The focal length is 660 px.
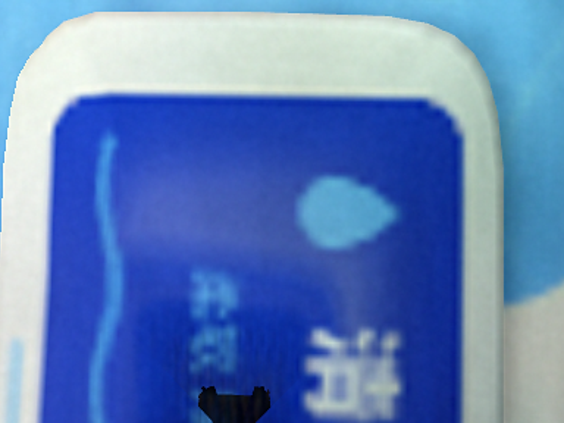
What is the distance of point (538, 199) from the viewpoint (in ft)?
0.280

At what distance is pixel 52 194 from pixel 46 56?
0.017m

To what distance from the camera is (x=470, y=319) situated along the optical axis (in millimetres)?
79

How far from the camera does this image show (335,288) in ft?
0.258

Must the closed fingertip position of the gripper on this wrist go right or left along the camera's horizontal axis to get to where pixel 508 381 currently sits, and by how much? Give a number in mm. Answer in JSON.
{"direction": "right", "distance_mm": 34}

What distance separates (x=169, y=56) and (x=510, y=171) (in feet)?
0.146

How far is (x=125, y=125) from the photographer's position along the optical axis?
0.079 m

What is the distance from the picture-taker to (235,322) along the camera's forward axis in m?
0.078

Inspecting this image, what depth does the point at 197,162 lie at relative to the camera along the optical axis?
7.9 centimetres

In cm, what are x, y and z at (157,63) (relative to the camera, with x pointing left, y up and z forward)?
(1.5, 1.8, 7.9)

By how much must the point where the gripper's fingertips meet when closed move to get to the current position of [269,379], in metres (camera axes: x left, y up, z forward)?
(-0.004, 0.012, -0.030)

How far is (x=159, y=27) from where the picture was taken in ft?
0.259

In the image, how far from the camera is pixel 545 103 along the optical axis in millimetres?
85

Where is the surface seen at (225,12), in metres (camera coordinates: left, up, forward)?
(0.007, 0.024, 0.081)

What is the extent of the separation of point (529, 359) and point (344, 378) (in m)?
0.025

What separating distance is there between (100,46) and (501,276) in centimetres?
5.6

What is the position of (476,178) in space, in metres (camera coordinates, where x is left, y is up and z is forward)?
(-0.023, 0.004, 0.080)

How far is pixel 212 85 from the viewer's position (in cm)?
7.9

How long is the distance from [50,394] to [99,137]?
3.2 centimetres

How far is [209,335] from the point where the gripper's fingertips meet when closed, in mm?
35

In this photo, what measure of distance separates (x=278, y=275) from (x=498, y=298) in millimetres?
27
